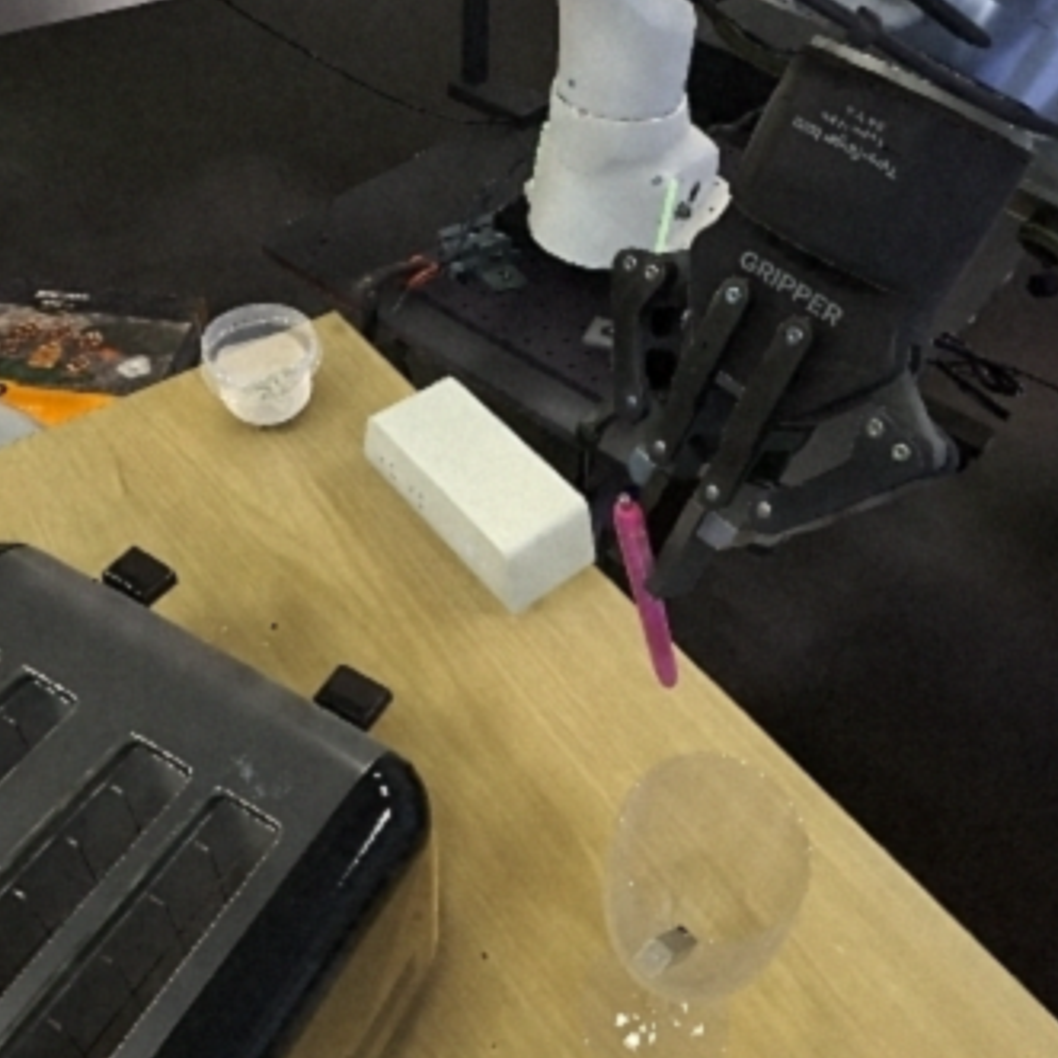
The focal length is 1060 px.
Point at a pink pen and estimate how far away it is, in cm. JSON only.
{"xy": [624, 509], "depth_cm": 33.4}
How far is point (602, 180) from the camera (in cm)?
91.3
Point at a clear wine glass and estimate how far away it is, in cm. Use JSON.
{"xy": [688, 826], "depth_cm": 49.1}
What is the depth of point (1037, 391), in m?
2.114
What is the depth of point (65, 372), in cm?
108.2
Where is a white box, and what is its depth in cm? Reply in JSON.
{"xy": [519, 525], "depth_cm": 72.9}
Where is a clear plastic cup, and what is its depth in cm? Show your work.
Location: (266, 346)
Edges: (262, 303), (262, 424)
Size in pixels = 424 − 303 = 121 px
Actual size ≈ 10.1 cm
Distance from the camera = focal length × actual size ÷ size in pixels = 1060 × 10.1 ÷ 121 = 88.5 cm
